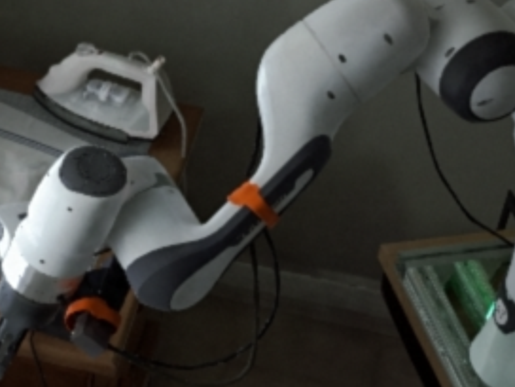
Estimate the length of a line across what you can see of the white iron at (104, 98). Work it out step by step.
Actual span ≈ 14.4 cm
Edges: (98, 137), (112, 53)
Span in the image = √((112 − 98)² + (137 − 53)²) = 85 px
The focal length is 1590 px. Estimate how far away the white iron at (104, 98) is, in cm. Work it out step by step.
Depth = focal length × actual span / span in the image = 1590 × 14.4 / 85 = 269.4 cm
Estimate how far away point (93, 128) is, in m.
2.683
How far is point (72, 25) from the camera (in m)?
2.987
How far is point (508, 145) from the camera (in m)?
2.931
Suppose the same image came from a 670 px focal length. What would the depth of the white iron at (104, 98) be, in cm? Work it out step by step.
Depth = focal length × actual span / span in the image = 670 × 14.4 / 85 = 113.5 cm
